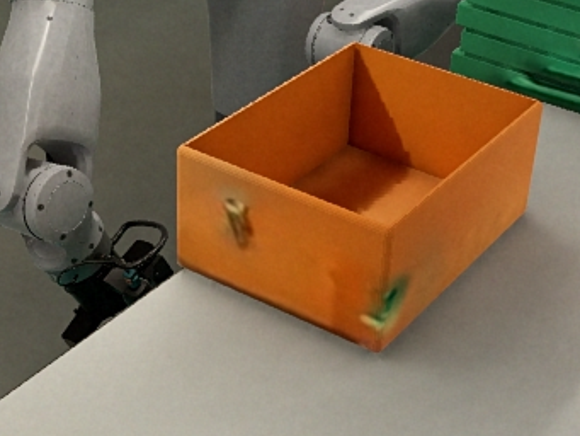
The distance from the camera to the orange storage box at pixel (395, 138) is 1080 mm.
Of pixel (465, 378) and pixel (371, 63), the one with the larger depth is pixel (371, 63).
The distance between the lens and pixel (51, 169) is 1236 mm.
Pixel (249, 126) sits 962 mm from the camera.
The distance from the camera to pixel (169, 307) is 909 mm.
